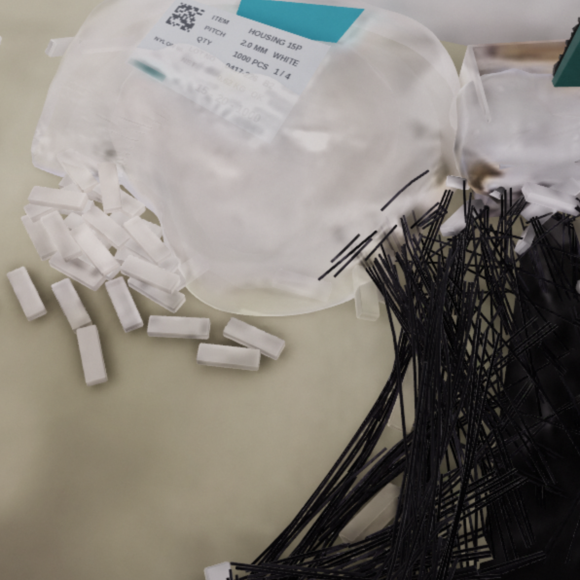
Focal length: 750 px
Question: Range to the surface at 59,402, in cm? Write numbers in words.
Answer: Thirty-eight centimetres

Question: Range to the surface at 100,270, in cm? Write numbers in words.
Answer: Forty-one centimetres

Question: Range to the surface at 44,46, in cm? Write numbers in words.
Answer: Fifty-two centimetres

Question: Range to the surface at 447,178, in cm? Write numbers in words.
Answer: Forty-two centimetres

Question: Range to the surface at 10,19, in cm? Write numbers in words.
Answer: Fifty-three centimetres

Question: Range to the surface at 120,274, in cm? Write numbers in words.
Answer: Forty-two centimetres

